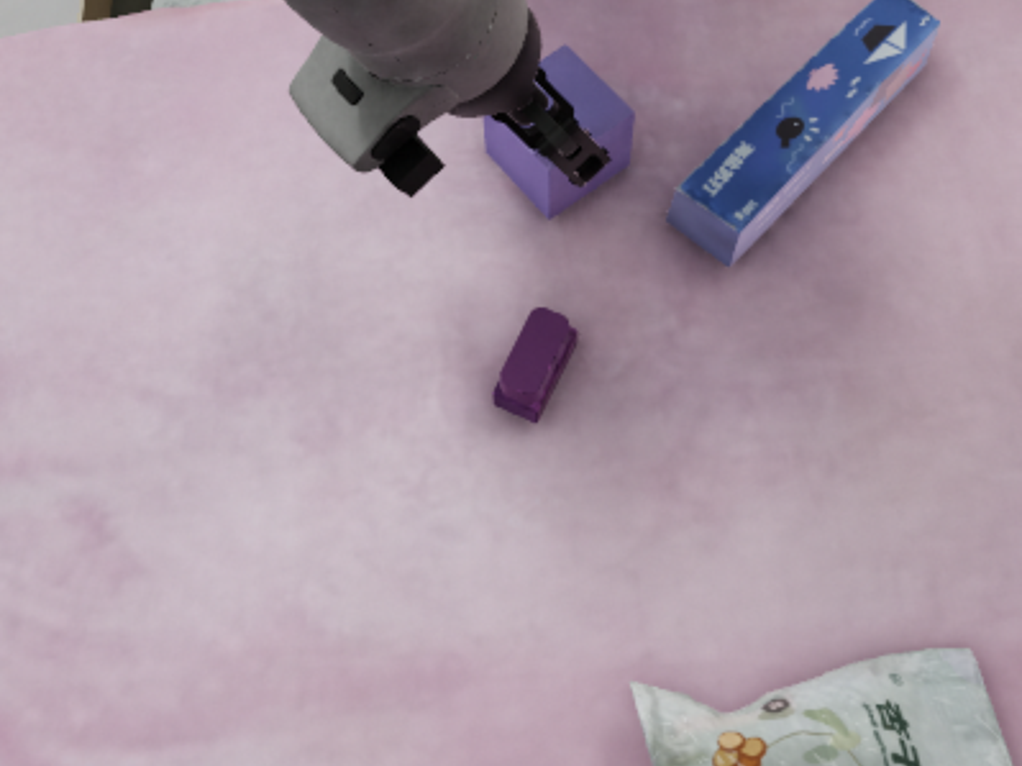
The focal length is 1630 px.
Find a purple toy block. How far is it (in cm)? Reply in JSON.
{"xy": [541, 354], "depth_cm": 100.1}
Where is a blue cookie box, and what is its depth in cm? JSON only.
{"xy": [785, 162], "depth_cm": 102.3}
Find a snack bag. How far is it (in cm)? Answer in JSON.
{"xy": [826, 746], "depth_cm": 86.4}
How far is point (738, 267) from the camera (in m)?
1.052
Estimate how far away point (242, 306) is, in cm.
108.6
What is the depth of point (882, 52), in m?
1.051
